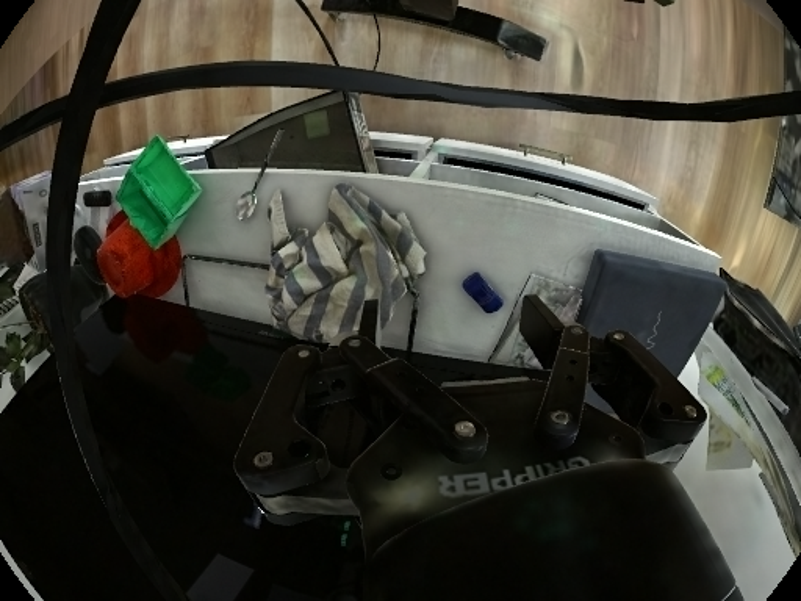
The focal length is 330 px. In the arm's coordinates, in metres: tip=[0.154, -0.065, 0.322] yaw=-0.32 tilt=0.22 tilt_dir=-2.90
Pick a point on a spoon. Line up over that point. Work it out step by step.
Spoon: at (244, 212)
Where the gripper would land: (456, 190)
Gap right in the image ≈ -0.324 m
Gap up in the image ≈ -0.027 m
Image right, in the arm's axes = (cos(yaw), sin(yaw)) = (cos(-0.32), sin(-0.32)) = (0.949, -0.315)
Image up, in the arm's axes = (-sin(yaw), cos(yaw)) = (0.315, 0.949)
Move = gap right * image right + gap up * image up = -0.324 * (0.949, -0.315) + (-0.027) * (0.315, 0.949) = (-0.316, 0.076) m
New position = tip + move = (0.154, -0.065) + (-0.316, 0.076) = (-0.162, 0.011) m
Length of the move = sqrt((-0.316)^2 + 0.076^2) = 0.325 m
Lined up already (within 0.02 m)? 0.325 >= 0.02, so no
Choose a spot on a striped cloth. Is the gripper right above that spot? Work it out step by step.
Striped cloth: at (323, 287)
Where the gripper would land: (456, 190)
Gap right in the image ≈ -0.174 m
Gap up in the image ≈ -0.122 m
Image right, in the arm's axes = (cos(yaw), sin(yaw)) = (cos(-0.32), sin(-0.32)) = (0.949, -0.315)
Image up, in the arm's axes = (-sin(yaw), cos(yaw)) = (0.315, 0.949)
Move = gap right * image right + gap up * image up = -0.174 * (0.949, -0.315) + (-0.122) * (0.315, 0.949) = (-0.204, -0.061) m
New position = tip + move = (0.154, -0.065) + (-0.204, -0.061) = (-0.050, -0.126) m
Length of the move = sqrt((-0.204)^2 + (-0.061)^2) = 0.213 m
Lined up (within 0.02 m)? 0.213 >= 0.02, so no
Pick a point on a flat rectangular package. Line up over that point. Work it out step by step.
Flat rectangular package: at (545, 284)
Where the gripper would land: (456, 190)
Gap right in the image ≈ 0.140 m
Gap up in the image ≈ -0.125 m
Image right, in the arm's axes = (cos(yaw), sin(yaw)) = (cos(-0.32), sin(-0.32)) = (0.949, -0.315)
Image up, in the arm's axes = (-sin(yaw), cos(yaw)) = (0.315, 0.949)
Move = gap right * image right + gap up * image up = 0.140 * (0.949, -0.315) + (-0.125) * (0.315, 0.949) = (0.093, -0.163) m
New position = tip + move = (0.154, -0.065) + (0.093, -0.163) = (0.247, -0.228) m
Length of the move = sqrt(0.093^2 + (-0.163)^2) = 0.188 m
Lined up already (within 0.02 m)? 0.188 >= 0.02, so no
